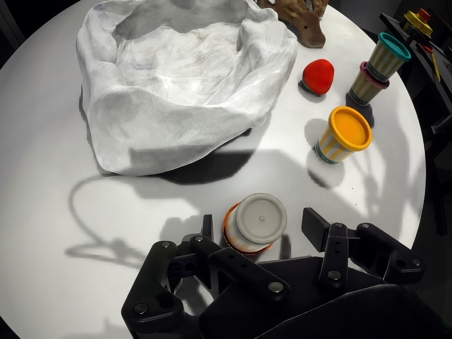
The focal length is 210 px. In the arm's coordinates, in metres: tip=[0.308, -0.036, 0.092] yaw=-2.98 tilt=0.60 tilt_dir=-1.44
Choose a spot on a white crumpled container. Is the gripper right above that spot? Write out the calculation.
White crumpled container: at (143, 82)
Where the gripper would land: (255, 219)
Gap right in the picture ≈ -0.125 m
Gap up in the picture ≈ 0.177 m
Picture right, in the arm's axes = (cos(yaw), sin(yaw)) = (cos(-2.98), sin(-2.98)) = (-0.987, -0.161)
Picture up, in the arm's axes = (-sin(yaw), cos(yaw)) = (0.161, -0.987)
Move = gap right · picture right + gap up · picture up = -0.125 · (-0.987, -0.161) + 0.177 · (0.161, -0.987) = (0.152, -0.155) m
New position = tip + move = (0.308, -0.036) + (0.152, -0.155) = (0.460, -0.191) m
Length of the move = √(0.152² + (-0.155)²) = 0.217 m
Lined up (within 0.02 m)? 0.217 ≥ 0.02, so no
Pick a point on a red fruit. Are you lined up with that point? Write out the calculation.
Red fruit: at (316, 71)
Where the gripper would land: (255, 219)
Gap right in the picture ≈ 0.096 m
Gap up in the picture ≈ 0.173 m
Picture right, in the arm's axes = (cos(yaw), sin(yaw)) = (cos(-2.98), sin(-2.98)) = (-0.987, -0.161)
Picture up, in the arm's axes = (-sin(yaw), cos(yaw)) = (0.161, -0.987)
Move = gap right · picture right + gap up · picture up = 0.096 · (-0.987, -0.161) + 0.173 · (0.161, -0.987) = (-0.067, -0.186) m
New position = tip + move = (0.308, -0.036) + (-0.067, -0.186) = (0.241, -0.222) m
Length of the move = √((-0.067)² + (-0.186)²) = 0.198 m
Lined up (within 0.02 m)? 0.198 ≥ 0.02, so no
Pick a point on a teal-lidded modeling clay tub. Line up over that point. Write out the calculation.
Teal-lidded modeling clay tub: at (381, 55)
Where the gripper would land: (255, 219)
Gap right in the picture ≈ 0.171 m
Gap up in the picture ≈ 0.167 m
Picture right, in the arm's axes = (cos(yaw), sin(yaw)) = (cos(-2.98), sin(-2.98)) = (-0.987, -0.161)
Picture up, in the arm's axes = (-sin(yaw), cos(yaw)) = (0.161, -0.987)
Move = gap right · picture right + gap up · picture up = 0.171 · (-0.987, -0.161) + 0.167 · (0.161, -0.987) = (-0.142, -0.192) m
New position = tip + move = (0.308, -0.036) + (-0.142, -0.192) = (0.166, -0.228) m
Length of the move = √((-0.142)² + (-0.192)²) = 0.239 m
Lined up before the move (within 0.02 m)? 0.239 ≥ 0.02, so no
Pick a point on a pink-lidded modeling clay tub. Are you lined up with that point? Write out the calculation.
Pink-lidded modeling clay tub: at (368, 90)
Where the gripper would land: (255, 219)
Gap right in the picture ≈ 0.181 m
Gap up in the picture ≈ 0.157 m
Picture right, in the arm's axes = (cos(yaw), sin(yaw)) = (cos(-2.98), sin(-2.98)) = (-0.987, -0.161)
Picture up, in the arm's axes = (-sin(yaw), cos(yaw)) = (0.161, -0.987)
Move = gap right · picture right + gap up · picture up = 0.181 · (-0.987, -0.161) + 0.157 · (0.161, -0.987) = (-0.153, -0.184) m
New position = tip + move = (0.308, -0.036) + (-0.153, -0.184) = (0.155, -0.220) m
Length of the move = √((-0.153)² + (-0.184)²) = 0.239 m
Lined up (within 0.02 m)? 0.239 ≥ 0.02, so no
